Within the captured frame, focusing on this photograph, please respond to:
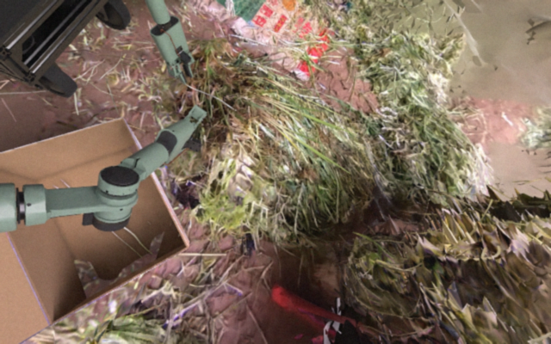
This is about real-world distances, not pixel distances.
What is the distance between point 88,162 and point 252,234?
2.096 ft

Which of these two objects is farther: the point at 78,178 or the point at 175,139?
the point at 78,178

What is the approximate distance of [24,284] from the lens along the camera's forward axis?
505mm

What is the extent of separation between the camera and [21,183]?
65.3 cm

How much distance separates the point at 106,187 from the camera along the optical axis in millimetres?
340

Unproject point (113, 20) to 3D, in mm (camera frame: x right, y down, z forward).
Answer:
(-623, -583, 867)

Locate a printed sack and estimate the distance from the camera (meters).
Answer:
(281, 15), 1.255 meters

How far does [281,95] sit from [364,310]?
2.602ft

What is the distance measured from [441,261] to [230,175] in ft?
2.27

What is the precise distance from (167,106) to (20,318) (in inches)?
28.99

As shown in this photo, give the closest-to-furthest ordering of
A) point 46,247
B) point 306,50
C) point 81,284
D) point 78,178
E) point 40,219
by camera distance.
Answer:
point 40,219 → point 46,247 → point 81,284 → point 78,178 → point 306,50

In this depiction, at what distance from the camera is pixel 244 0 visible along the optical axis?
46.98 inches

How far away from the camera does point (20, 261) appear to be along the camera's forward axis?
0.52m

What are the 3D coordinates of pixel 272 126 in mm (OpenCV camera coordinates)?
(-12, -173, 863)

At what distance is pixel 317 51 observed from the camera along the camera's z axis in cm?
128.2

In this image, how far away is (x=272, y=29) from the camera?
1222mm

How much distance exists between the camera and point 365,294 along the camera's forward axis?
2.404 feet

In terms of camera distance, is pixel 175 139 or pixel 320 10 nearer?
pixel 175 139
